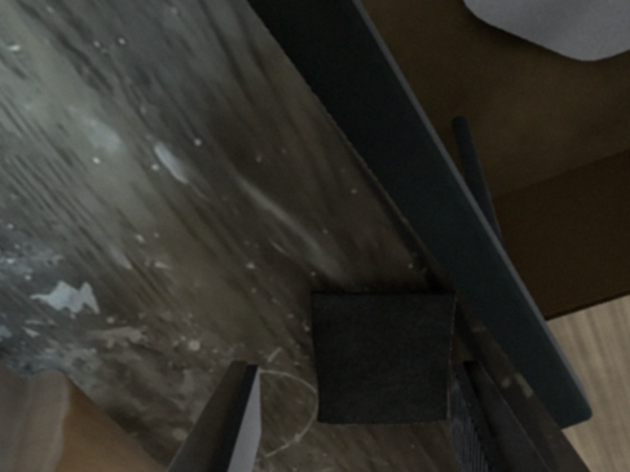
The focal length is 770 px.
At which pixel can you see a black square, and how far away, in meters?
(362, 344), 0.208 meters

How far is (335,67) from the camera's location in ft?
0.693

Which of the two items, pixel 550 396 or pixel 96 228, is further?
pixel 550 396

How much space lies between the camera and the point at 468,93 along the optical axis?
95.1 centimetres

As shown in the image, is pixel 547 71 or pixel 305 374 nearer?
pixel 305 374

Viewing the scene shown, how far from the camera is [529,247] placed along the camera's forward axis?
90.6 centimetres

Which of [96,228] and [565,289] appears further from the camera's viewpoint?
[565,289]

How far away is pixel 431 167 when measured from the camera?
0.226 metres

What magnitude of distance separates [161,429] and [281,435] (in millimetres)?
36

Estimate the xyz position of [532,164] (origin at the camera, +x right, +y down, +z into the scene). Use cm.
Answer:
(28.3, -9.3, 99.9)

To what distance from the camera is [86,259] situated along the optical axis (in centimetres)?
20.2

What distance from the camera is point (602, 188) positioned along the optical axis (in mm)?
937

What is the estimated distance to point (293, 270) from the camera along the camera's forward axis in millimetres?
201

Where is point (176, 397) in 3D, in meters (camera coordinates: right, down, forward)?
(-0.040, 0.047, 0.228)

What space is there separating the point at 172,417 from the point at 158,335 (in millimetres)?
31

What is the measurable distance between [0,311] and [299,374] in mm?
83

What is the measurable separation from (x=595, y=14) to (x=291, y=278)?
77.2 cm

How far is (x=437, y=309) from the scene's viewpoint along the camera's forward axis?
20.2cm
